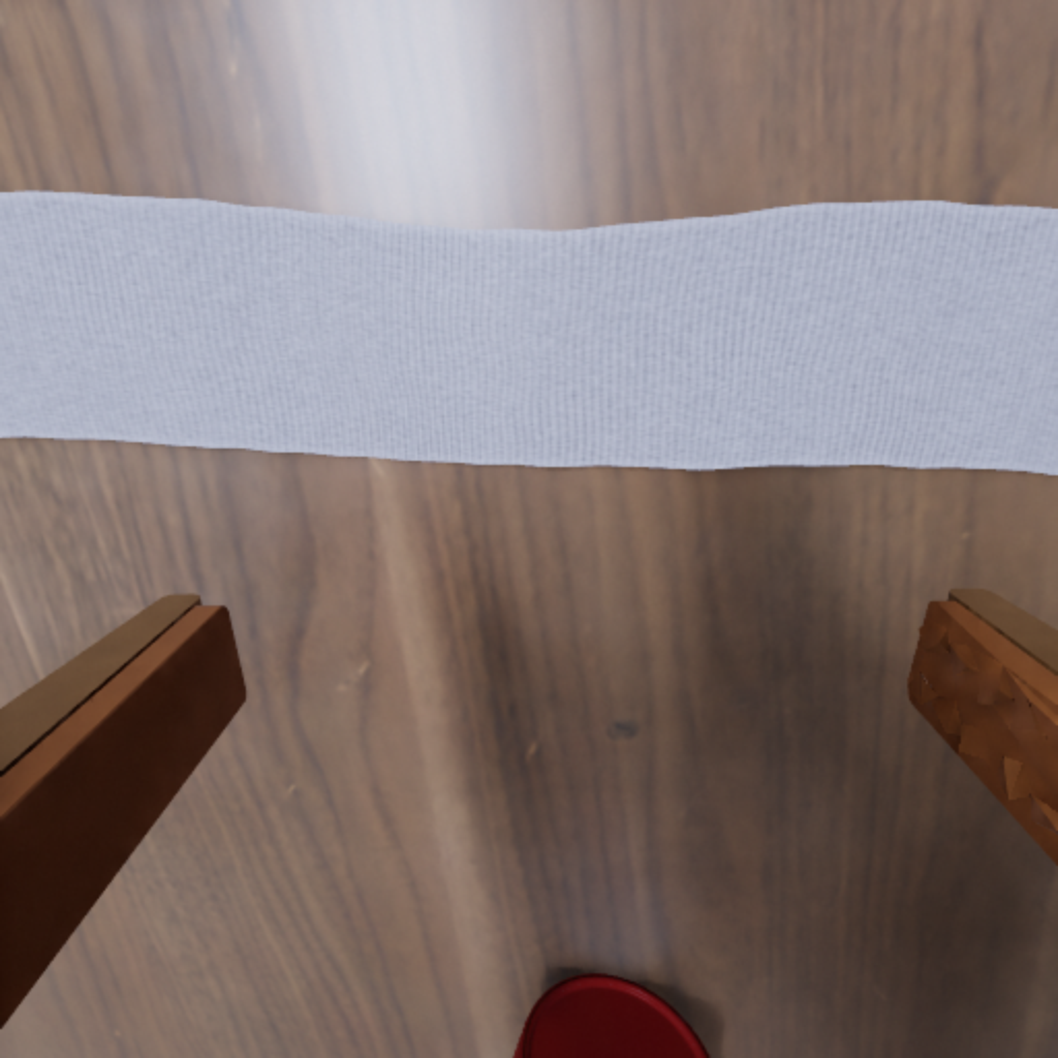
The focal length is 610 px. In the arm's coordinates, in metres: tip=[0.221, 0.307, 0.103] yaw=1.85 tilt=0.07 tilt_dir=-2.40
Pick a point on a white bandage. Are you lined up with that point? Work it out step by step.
White bandage: at (885, 327)
Going straight down, the gripper lands at: (566, 478)
Gap right in the image ≈ 0.068 m
Gap up in the image ≈ 0.033 m
Image right, in the arm's axes = (cos(yaw), sin(yaw)) = (cos(1.85), sin(1.85)) = (-0.276, 0.961)
Image up, in the arm's axes = (-sin(yaw), cos(yaw)) = (-0.961, -0.276)
Move = gap right × image right + gap up × image up = 0.068 × (-0.276, 0.961) + 0.033 × (-0.961, -0.276) = (-0.050, 0.056) m
Target = tip + move = (0.221, 0.307) + (-0.050, 0.056) = (0.171, 0.363) m
Length of the move = √((-0.050)² + 0.056²) = 0.075 m
Lined up (within 0.02 m)? 0.075 ≥ 0.02, so no
